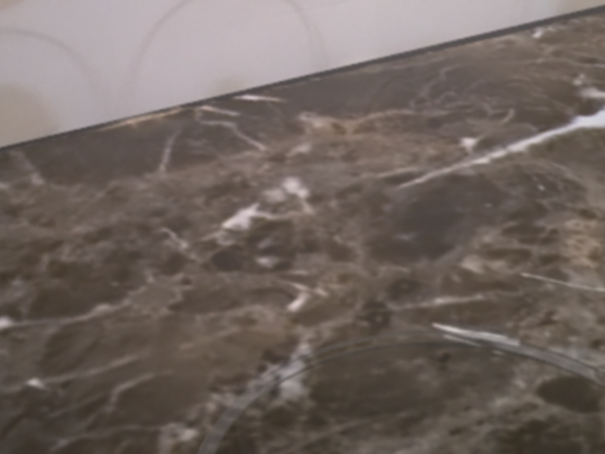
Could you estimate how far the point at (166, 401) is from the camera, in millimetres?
320 mm.
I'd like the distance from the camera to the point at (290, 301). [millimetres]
362 mm.
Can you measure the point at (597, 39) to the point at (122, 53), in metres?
0.224 m.
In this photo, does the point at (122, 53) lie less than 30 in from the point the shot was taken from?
Yes.
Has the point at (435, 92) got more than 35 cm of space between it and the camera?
Yes.
